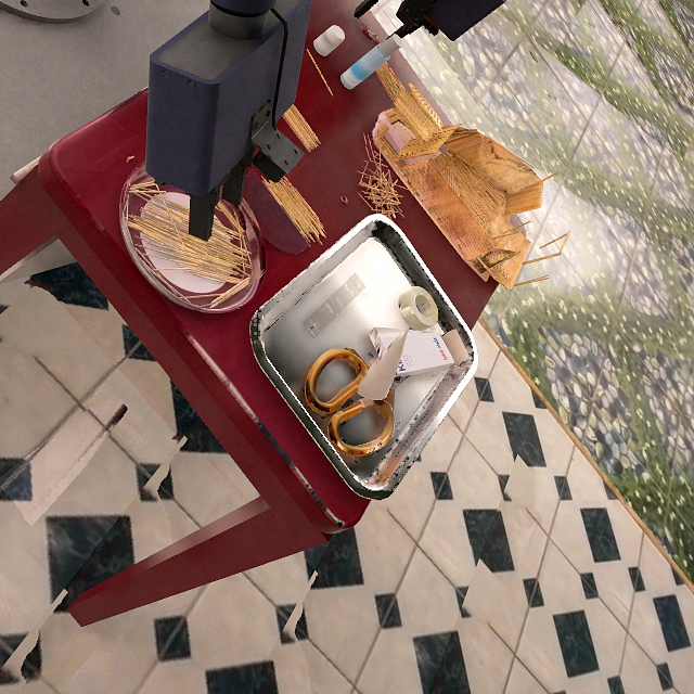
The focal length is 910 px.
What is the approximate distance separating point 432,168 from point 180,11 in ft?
1.35

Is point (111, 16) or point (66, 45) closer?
point (66, 45)

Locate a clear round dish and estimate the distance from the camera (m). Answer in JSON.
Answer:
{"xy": [133, 204], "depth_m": 0.782}

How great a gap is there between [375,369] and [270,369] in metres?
0.12

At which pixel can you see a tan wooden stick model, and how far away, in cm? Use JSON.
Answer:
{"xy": [457, 201], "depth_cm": 108.5}

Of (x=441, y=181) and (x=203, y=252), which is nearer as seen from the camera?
(x=203, y=252)

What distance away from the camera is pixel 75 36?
3.432 feet

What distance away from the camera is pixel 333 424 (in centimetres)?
83.9

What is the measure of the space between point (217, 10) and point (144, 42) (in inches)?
24.05

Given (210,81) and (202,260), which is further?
(202,260)

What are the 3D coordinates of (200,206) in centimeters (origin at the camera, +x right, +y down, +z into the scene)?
(-10.6, -10.1, 65.3)

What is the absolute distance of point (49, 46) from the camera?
39.87 inches

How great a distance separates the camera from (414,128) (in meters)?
1.06

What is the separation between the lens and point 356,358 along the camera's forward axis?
896 millimetres

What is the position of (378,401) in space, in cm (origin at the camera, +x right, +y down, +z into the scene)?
(3.2, 5.4, 89.4)

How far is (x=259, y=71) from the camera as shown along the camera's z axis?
587 millimetres

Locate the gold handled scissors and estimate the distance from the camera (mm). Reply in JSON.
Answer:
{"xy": [388, 407], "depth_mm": 900}

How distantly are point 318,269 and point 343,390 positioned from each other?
126 millimetres

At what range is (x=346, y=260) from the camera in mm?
959

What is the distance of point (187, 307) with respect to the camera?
0.78 metres
